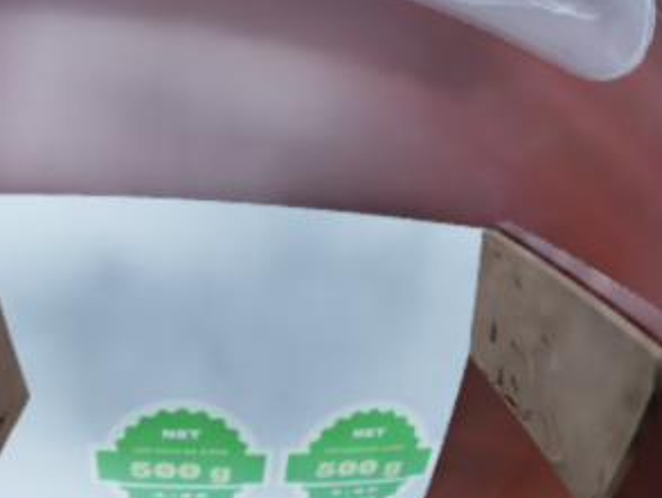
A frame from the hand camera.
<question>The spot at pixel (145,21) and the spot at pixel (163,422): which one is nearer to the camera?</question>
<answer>spot at pixel (145,21)</answer>
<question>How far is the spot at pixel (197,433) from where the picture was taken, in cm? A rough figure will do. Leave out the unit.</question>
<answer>13</answer>
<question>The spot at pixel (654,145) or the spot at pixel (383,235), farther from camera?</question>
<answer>spot at pixel (654,145)</answer>
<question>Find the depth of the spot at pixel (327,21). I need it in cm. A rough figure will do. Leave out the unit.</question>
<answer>12</answer>
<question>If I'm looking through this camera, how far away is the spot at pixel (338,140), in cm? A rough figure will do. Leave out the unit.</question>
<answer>13</answer>
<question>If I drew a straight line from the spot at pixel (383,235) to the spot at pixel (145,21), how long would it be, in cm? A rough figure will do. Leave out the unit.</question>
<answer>8</answer>
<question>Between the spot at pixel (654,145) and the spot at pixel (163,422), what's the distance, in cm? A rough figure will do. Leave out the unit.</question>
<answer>20</answer>
